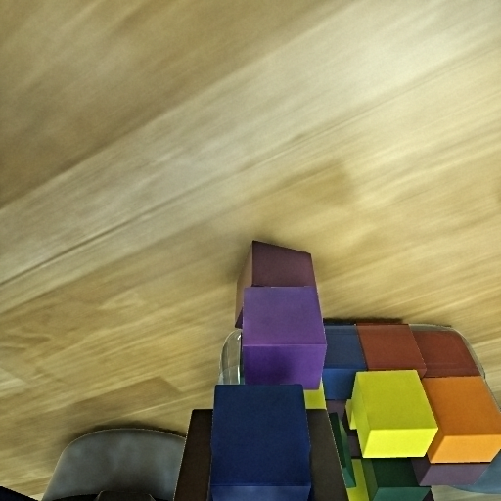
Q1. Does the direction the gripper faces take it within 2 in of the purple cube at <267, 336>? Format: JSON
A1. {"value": true}

